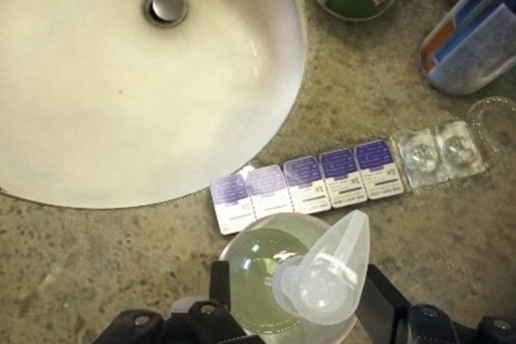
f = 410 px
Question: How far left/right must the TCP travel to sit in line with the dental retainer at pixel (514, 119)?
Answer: 8.4 inches right

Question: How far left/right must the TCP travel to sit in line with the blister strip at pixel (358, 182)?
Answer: 3.1 inches right

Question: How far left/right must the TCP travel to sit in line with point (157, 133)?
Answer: 3.9 inches left

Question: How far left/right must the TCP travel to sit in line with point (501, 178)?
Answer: 7.9 inches right

